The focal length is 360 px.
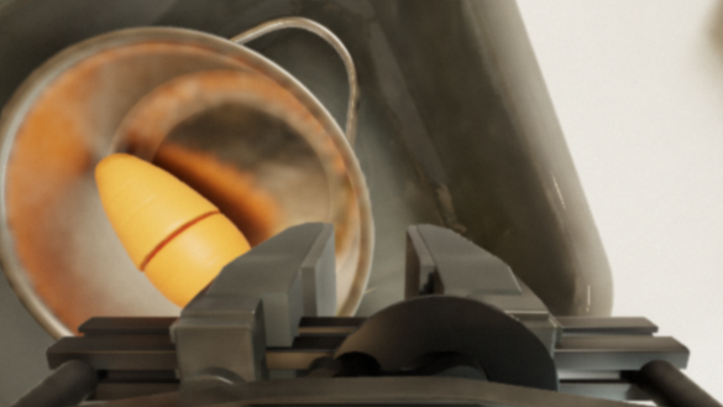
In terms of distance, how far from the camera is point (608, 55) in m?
0.093

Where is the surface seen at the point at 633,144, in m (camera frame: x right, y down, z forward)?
(0.077, -0.017, 0.099)

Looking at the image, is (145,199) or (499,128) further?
(145,199)

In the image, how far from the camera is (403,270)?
0.561 feet

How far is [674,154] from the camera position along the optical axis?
3.90 inches

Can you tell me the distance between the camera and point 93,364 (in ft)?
0.185

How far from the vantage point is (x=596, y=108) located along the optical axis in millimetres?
97

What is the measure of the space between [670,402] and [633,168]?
7.4 cm

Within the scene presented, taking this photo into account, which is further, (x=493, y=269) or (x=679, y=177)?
(x=679, y=177)

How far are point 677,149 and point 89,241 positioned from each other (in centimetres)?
20.8

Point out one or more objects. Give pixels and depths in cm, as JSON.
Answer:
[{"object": "orange carrot", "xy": [156, 208], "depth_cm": 13.3}]

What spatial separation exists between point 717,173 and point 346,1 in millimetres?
136

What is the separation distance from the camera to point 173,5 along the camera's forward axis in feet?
0.394

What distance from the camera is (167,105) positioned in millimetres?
154

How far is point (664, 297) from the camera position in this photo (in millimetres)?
110

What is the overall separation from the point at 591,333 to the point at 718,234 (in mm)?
82

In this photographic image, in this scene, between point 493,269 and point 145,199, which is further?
point 145,199

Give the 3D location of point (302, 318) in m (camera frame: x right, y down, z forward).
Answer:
(-0.010, 0.020, 0.064)
